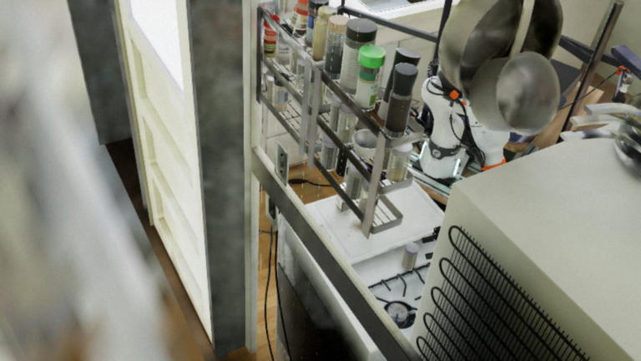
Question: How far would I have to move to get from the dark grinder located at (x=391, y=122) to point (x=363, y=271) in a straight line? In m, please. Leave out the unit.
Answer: 0.82

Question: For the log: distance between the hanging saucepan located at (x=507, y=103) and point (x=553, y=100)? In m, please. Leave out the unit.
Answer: 0.09

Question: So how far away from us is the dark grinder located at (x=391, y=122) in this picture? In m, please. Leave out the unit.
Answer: 1.16

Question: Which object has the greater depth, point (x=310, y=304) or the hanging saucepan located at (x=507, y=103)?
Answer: point (x=310, y=304)

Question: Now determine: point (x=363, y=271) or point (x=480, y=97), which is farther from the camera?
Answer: point (x=363, y=271)

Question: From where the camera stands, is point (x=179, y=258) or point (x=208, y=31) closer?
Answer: point (x=208, y=31)

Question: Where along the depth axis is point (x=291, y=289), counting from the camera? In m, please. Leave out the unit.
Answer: 2.06

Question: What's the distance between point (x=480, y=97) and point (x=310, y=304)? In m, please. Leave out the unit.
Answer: 1.02

